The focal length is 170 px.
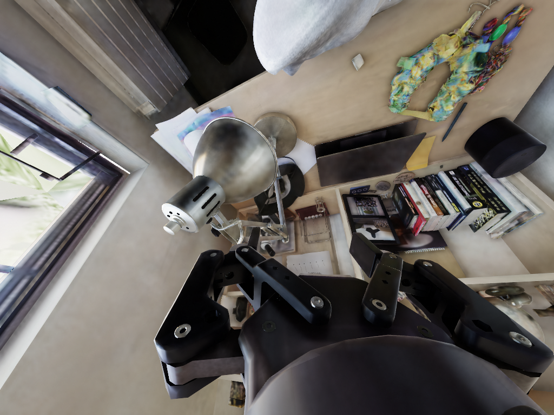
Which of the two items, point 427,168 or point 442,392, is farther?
point 427,168

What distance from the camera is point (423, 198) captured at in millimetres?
730

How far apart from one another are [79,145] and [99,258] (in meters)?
0.48

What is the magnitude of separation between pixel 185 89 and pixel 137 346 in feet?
4.38

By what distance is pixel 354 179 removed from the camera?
80.3 centimetres

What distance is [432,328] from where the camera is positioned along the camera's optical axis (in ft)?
0.23

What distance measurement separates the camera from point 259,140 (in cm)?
25.3

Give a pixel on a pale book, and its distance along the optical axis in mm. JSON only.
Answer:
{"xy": [504, 195], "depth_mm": 606}

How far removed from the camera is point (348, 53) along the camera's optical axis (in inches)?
17.60

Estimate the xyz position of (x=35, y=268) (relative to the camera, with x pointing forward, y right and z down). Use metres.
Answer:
(0.534, -0.764, 0.193)

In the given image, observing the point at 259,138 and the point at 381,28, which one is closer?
the point at 259,138

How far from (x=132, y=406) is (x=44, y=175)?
2.622 ft

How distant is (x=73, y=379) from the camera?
446 mm

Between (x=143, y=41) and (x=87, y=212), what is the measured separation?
0.76 metres

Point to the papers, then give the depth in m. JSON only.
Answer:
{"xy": [167, 128], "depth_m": 0.625}

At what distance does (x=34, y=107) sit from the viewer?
1.817ft

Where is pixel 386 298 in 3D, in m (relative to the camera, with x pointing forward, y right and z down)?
(0.073, 0.047, 0.039)

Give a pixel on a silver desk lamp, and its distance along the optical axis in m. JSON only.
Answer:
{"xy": [232, 155], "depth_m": 0.232}

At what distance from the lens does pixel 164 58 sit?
0.82m

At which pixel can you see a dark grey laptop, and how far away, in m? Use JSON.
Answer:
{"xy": [363, 152], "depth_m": 0.615}

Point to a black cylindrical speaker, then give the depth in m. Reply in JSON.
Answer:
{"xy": [509, 144], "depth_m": 0.528}

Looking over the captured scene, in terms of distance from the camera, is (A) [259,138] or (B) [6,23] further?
(B) [6,23]
